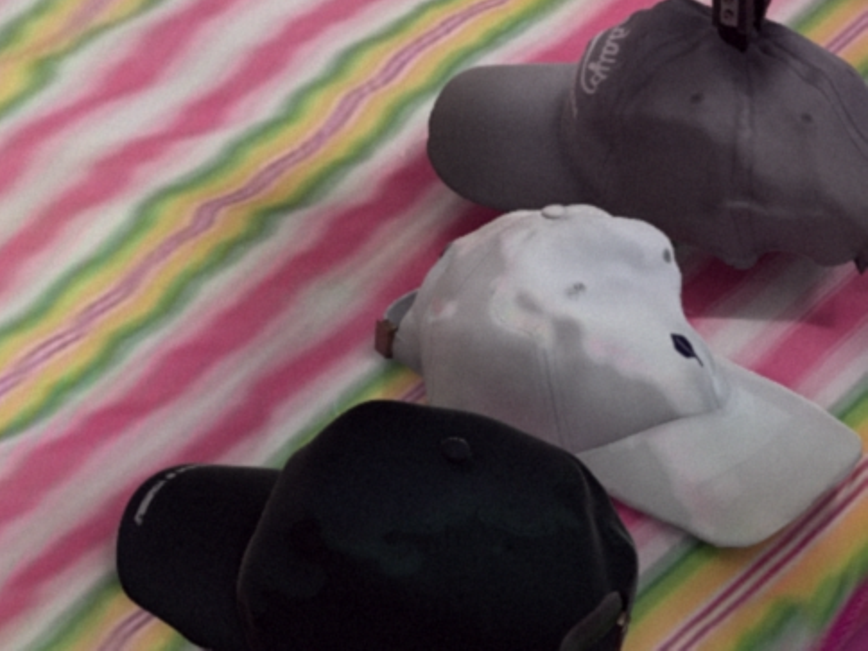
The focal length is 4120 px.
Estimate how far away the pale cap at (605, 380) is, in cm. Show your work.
Physical size ≈ 24.3 cm
Edges: (464, 234), (761, 541)
Size in the image = √((761 − 464)² + (541 − 234)²) = 427 px
Depth = focal length × physical size ÷ size in the image = 4120 × 24.3 ÷ 427 = 234.5 cm
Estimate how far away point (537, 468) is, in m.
2.05
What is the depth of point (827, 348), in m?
2.31
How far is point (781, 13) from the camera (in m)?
2.60
